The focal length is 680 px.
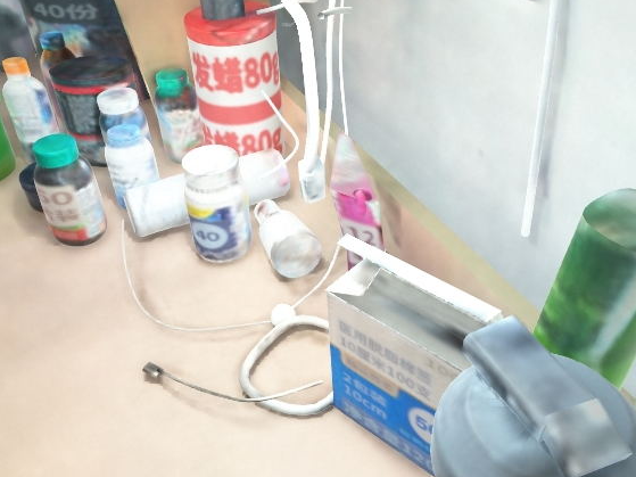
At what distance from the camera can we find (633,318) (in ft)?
1.080

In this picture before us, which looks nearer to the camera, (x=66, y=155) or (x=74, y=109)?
(x=66, y=155)

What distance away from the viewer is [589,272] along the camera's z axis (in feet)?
1.081

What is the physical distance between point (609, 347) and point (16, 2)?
0.953 m

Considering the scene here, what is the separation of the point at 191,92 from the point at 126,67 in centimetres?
7.7

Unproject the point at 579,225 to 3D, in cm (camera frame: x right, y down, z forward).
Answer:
(12.9, -0.6, 33.1)

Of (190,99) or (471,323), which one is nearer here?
(471,323)

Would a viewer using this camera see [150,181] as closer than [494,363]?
No

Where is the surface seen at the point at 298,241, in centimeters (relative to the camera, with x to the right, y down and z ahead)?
(-1.8, 0.3, 64.6)

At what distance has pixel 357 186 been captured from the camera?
51.7cm

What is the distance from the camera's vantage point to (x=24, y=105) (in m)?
0.802

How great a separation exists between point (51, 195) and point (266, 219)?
0.684ft

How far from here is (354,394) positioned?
0.514m

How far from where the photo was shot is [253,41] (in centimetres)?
71.7

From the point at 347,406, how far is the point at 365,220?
0.476 feet

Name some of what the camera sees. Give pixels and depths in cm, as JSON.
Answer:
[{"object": "grey shaker bottle", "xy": [508, 462], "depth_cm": 27.3}]

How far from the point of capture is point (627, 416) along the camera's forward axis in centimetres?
28.6

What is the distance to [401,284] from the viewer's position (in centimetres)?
47.6
